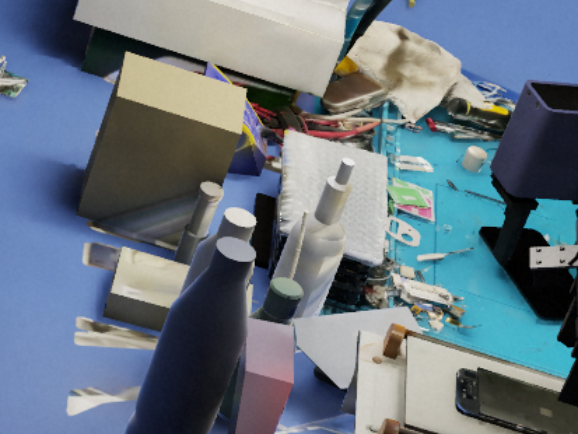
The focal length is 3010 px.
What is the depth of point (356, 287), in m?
2.36
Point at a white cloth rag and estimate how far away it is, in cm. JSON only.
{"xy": [416, 80], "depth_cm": 265.8}
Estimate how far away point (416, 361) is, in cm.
213.0
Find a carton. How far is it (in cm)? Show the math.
Position in the image: (133, 191)
Endpoints: (137, 233), (188, 71)
Size in the image = sqrt((188 - 137)^2 + (233 - 71)^2) = 170 px
Actual size ≈ 13.3 cm
Depth = focal length * actual size / size in the image = 3010 * 13.3 / 170 = 235.5 cm
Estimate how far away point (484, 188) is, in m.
2.61
